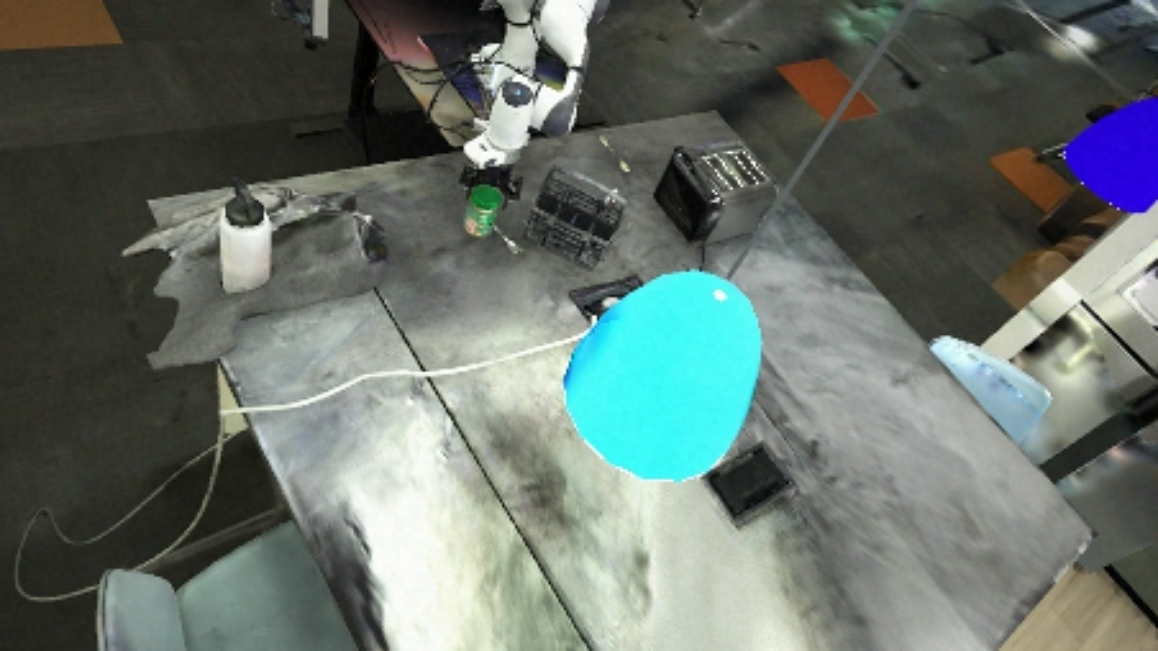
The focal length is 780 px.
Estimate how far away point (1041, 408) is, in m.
2.599
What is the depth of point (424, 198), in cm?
202.3
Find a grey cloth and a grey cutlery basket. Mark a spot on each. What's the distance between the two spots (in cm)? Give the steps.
Grey cloth: at (326, 267), depth ≈ 168.7 cm
Grey cutlery basket: at (554, 214), depth ≈ 199.7 cm
Offset in the image plane ≈ 48.9 cm
Depth offset = 199.7 − 168.7 = 31.0 cm
Straight-line distance = √(offset in the image plane² + depth offset²) = √(48.9² + 31.0²) = 57.9 cm
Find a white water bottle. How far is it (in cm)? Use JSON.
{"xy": [239, 242], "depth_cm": 151.8}
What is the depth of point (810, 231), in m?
2.548
